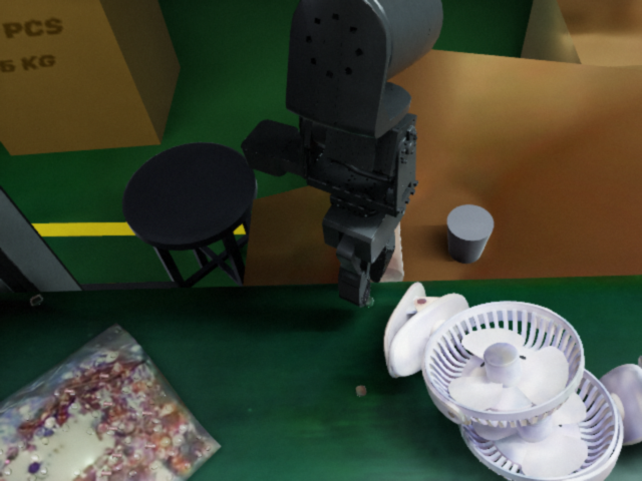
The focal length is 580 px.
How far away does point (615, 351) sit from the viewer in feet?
2.17

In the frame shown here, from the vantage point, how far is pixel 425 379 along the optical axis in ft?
1.87

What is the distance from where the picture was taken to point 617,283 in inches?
28.11

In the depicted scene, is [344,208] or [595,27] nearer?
[344,208]

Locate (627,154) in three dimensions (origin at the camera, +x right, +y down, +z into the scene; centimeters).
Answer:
(54.8, -15.3, 103.8)

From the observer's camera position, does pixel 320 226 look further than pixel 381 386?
Yes

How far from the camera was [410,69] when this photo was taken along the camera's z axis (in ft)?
4.03

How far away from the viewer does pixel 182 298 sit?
75.5cm

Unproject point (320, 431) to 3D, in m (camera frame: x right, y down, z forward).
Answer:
(-0.001, 0.210, 0.638)

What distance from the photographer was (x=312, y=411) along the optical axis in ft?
2.14

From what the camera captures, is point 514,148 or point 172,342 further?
point 514,148

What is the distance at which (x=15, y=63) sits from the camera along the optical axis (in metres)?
1.76

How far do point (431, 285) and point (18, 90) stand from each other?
1650 mm

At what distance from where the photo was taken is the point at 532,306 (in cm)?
60.3

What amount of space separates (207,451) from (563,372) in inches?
14.82

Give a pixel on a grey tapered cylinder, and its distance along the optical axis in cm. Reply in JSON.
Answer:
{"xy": [471, 222], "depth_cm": 88.5}

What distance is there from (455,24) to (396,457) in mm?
2064

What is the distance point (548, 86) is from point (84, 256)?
1.38 m
